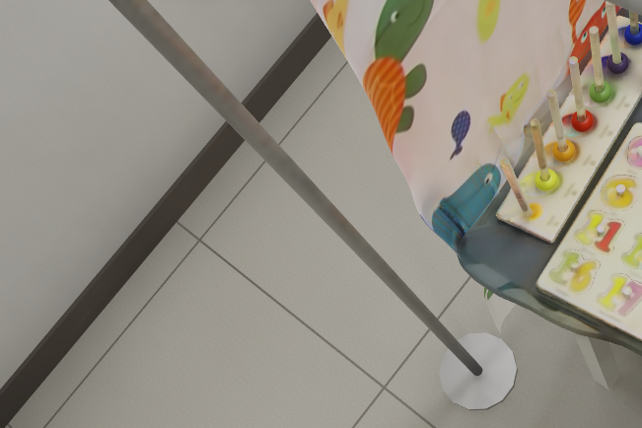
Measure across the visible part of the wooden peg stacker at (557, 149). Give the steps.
Physical size ~ 28.7 cm
Edge pixels: (512, 225), (638, 18)
Size in pixels = sqrt((638 - 512)**2 + (225 - 18)**2) = 242 px
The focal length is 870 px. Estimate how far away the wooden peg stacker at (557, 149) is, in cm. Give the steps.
Depth = focal length * physical size / size in pixels = 870 * 28.7 / 242 = 103.2 cm
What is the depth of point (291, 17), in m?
2.015
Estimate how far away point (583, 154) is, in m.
1.028
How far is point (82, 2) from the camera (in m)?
1.586
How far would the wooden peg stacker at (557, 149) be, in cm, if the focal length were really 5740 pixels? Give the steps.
Depth = focal length * physical size / size in pixels = 5740 * 28.7 / 242 = 680.7 cm
